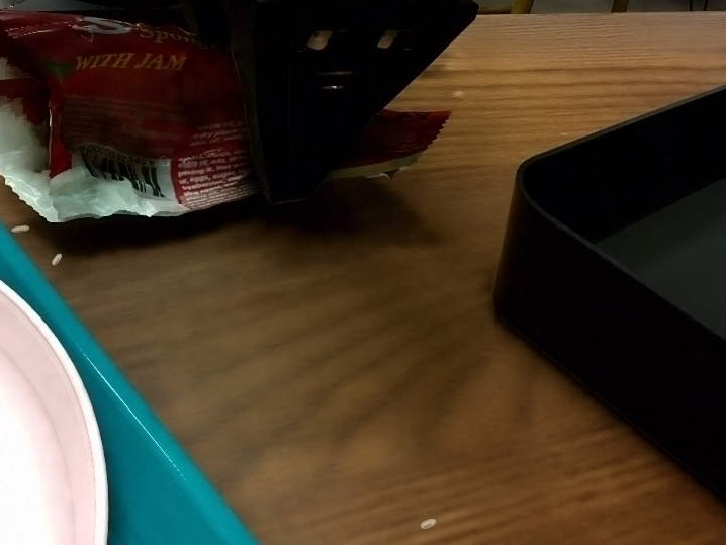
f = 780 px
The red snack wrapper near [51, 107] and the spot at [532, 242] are 139 millimetres apart.
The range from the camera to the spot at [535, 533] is 191 millimetres.
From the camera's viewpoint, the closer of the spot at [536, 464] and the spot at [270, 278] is the spot at [536, 464].
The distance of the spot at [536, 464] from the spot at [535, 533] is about 21 millimetres.
